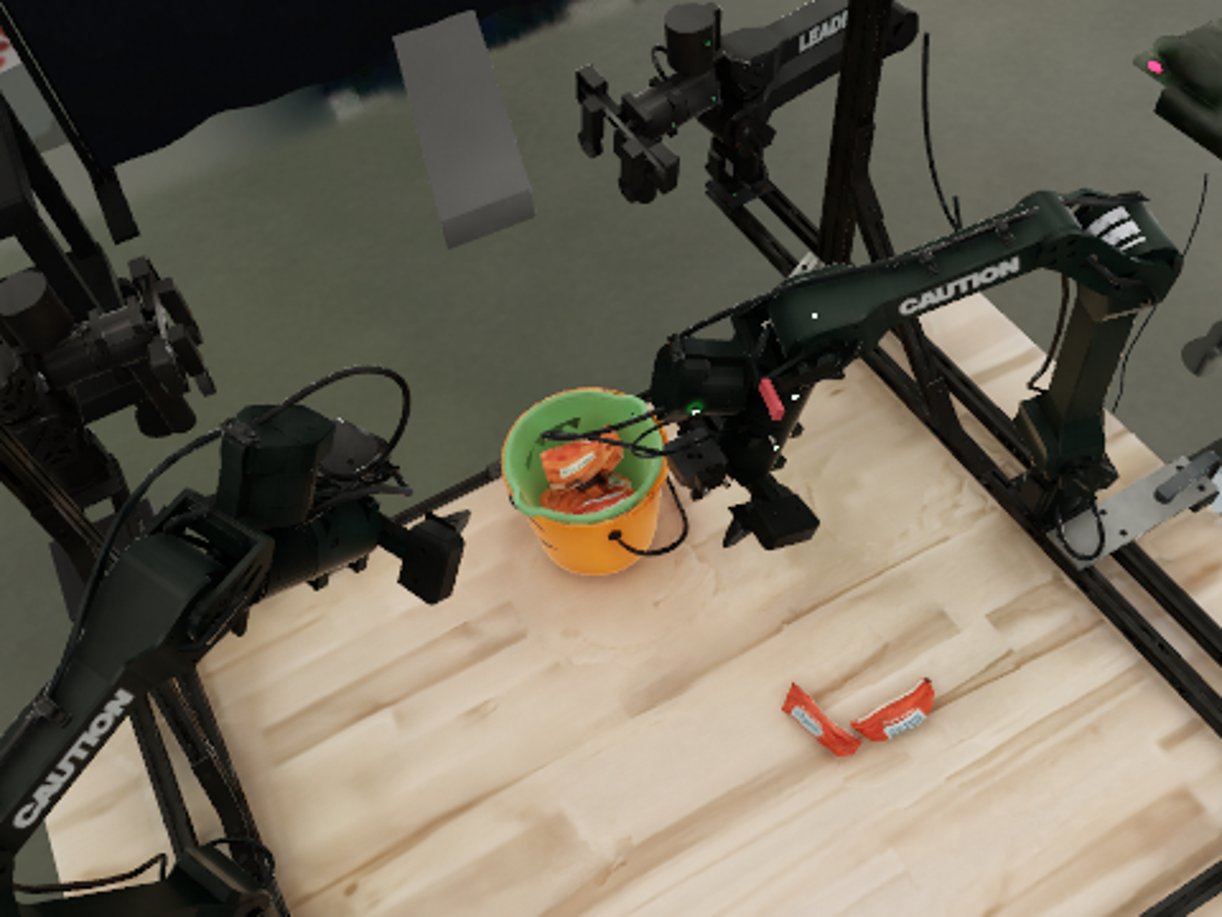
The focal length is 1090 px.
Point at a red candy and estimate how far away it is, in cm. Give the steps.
Position in the image: (879, 719)
Endpoints: (863, 736), (933, 693)
Apparent size = sqrt((933 - 863)^2 + (736 - 693)^2) = 82 px
Actual size ≈ 8.4 cm
Depth = focal length * actual size / apparent size = 1090 * 8.4 / 82 = 111.7 cm
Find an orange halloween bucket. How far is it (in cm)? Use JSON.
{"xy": [625, 536], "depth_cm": 111.6}
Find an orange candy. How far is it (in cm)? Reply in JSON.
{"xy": [581, 464], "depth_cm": 114.2}
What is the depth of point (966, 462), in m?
1.220
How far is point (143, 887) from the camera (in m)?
0.813
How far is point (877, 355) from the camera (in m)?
1.309
